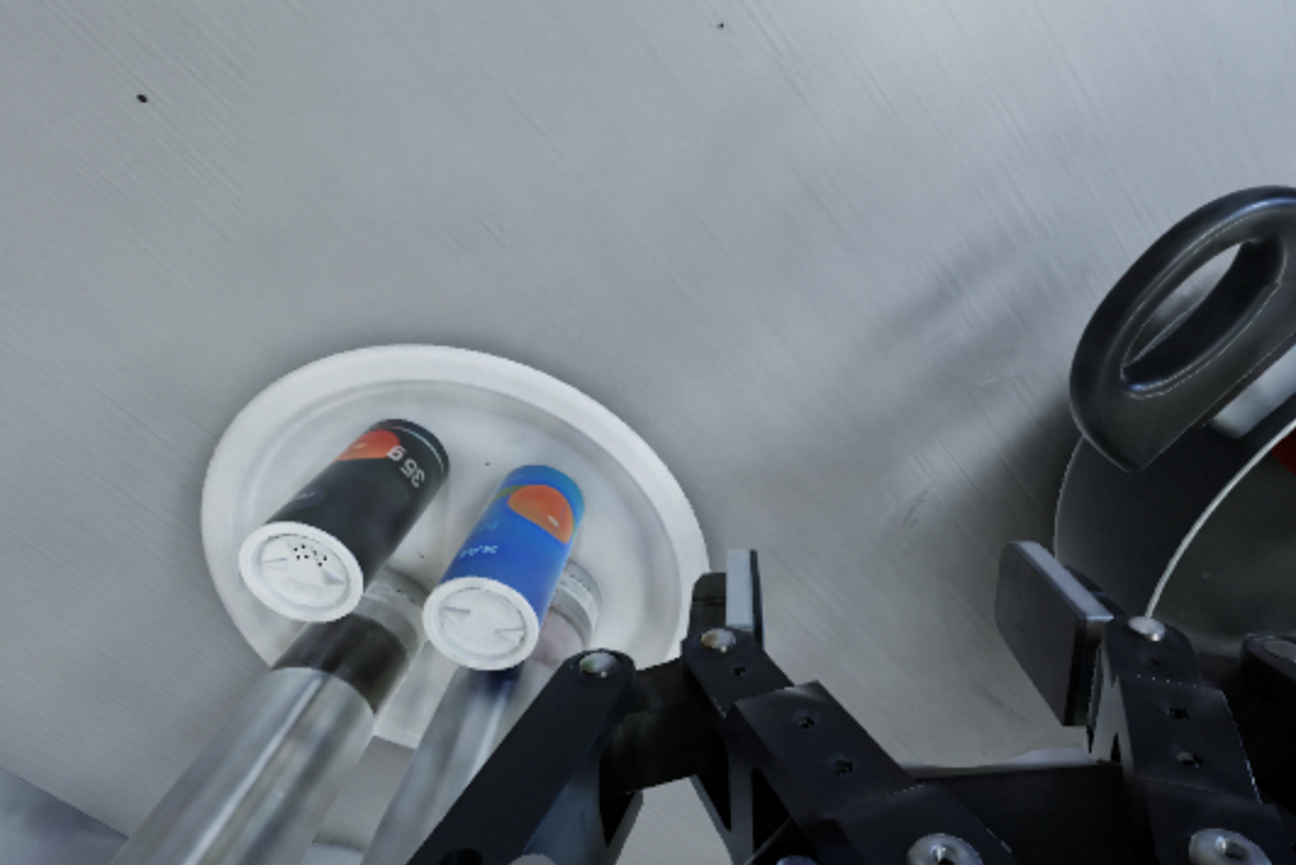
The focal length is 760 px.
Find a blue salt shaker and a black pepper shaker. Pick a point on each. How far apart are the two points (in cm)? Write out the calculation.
Blue salt shaker: pixel (520, 554), depth ≈ 27.8 cm
Black pepper shaker: pixel (398, 478), depth ≈ 29.5 cm
Gap across the image ≈ 5.9 cm
Depth gap = 29.5 - 27.8 = 1.7 cm
Straight-line distance = √(gap across the image² + depth gap²) = √(5.9² + 1.7²) = 6.1 cm
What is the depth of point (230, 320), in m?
0.310
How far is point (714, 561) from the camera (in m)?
0.364
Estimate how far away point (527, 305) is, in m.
0.306
